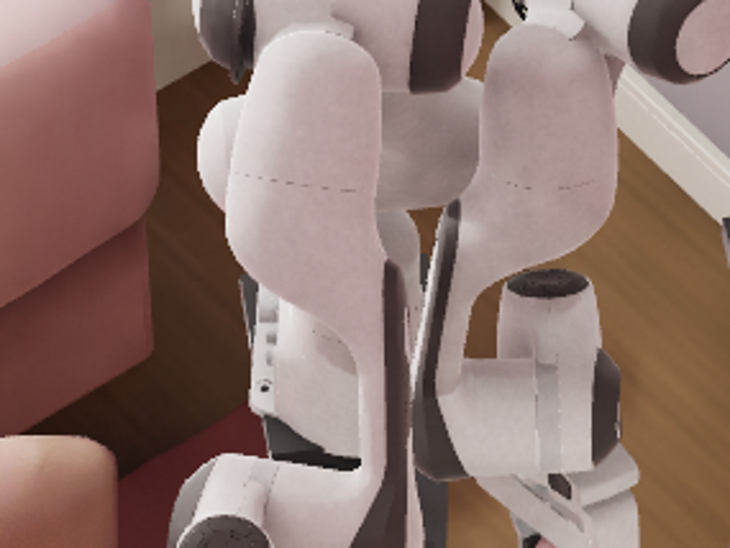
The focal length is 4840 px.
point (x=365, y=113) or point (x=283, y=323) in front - point (x=365, y=113)
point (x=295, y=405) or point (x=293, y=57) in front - point (x=293, y=57)
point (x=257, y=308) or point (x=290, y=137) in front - point (x=290, y=137)
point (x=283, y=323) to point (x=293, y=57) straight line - 0.7 m
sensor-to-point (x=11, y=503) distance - 4.5 m
